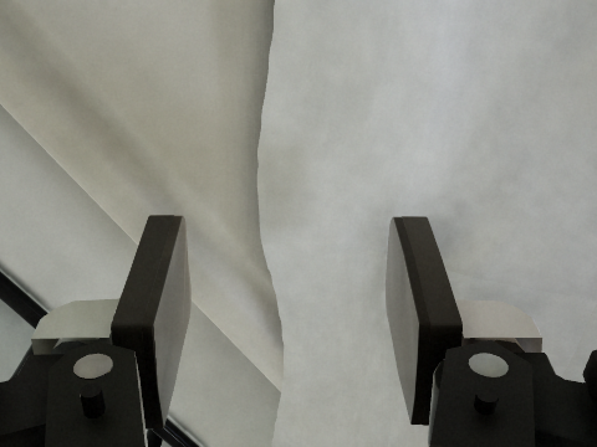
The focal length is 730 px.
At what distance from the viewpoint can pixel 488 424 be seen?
0.298 ft

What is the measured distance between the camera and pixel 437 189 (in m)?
0.165

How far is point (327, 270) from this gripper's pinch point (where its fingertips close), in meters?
0.030

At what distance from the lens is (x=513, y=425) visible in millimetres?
90

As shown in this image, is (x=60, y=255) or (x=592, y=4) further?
(x=60, y=255)

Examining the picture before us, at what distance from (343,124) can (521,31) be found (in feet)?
0.139

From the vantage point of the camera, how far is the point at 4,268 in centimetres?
23.8

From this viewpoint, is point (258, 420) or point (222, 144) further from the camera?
point (258, 420)

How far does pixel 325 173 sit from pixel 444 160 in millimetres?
27

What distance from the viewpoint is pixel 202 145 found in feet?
0.557

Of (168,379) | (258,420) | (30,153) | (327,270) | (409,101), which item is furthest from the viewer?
(258,420)

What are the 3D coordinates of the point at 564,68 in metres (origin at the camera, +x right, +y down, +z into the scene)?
(0.057, -0.033, 0.157)

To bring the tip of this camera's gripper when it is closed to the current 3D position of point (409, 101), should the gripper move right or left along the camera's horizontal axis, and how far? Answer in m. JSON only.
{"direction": "right", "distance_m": 0.025}

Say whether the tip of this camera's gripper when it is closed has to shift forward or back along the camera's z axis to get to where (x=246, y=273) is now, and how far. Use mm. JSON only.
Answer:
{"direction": "forward", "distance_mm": 43}

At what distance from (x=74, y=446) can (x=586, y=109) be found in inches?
4.92

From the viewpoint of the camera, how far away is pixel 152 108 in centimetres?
16.5

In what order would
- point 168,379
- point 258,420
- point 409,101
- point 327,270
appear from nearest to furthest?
point 168,379 → point 409,101 → point 327,270 → point 258,420

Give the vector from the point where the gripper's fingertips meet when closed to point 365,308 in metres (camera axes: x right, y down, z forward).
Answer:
(0.018, 0.015, 0.035)

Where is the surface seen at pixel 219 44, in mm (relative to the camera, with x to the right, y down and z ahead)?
(-17, -39, 158)

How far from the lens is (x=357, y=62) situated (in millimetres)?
146

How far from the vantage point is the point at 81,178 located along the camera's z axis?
0.174 m

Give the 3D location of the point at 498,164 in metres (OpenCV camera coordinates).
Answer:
(0.044, -0.013, 0.162)

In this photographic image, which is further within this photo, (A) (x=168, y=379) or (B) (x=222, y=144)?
(B) (x=222, y=144)

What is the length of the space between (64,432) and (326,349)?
4.27 inches

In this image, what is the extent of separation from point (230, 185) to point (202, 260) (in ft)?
0.076

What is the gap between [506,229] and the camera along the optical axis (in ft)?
0.534

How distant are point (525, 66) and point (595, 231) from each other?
0.039 meters
